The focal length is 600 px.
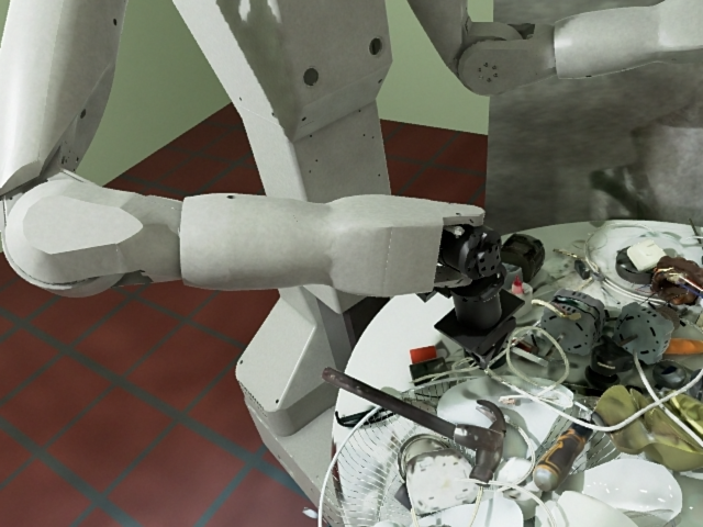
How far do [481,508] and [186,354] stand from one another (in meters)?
1.589

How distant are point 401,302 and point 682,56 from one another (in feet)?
2.070

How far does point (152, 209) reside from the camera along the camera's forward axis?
61.2 cm

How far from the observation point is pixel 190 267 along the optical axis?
616 mm

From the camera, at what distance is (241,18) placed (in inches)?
33.69

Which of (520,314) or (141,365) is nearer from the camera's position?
(520,314)

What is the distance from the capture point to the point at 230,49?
0.940m

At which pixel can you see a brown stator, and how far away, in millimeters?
[669, 276], 1016 millimeters

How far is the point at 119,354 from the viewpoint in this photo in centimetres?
224.6

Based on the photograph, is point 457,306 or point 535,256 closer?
point 457,306

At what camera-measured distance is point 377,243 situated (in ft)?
2.082

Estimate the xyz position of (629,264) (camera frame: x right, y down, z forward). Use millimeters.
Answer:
(514, 1, 1114)

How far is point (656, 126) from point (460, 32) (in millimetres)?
515

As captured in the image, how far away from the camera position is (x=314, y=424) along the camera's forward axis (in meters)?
1.545

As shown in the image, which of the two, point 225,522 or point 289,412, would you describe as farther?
point 225,522

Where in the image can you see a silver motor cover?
(649, 340)

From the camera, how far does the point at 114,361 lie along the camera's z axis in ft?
7.277

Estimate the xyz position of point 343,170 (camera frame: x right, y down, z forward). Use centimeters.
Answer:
(-1.4, -15.9, 103.7)

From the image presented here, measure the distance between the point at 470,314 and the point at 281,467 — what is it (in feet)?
3.909
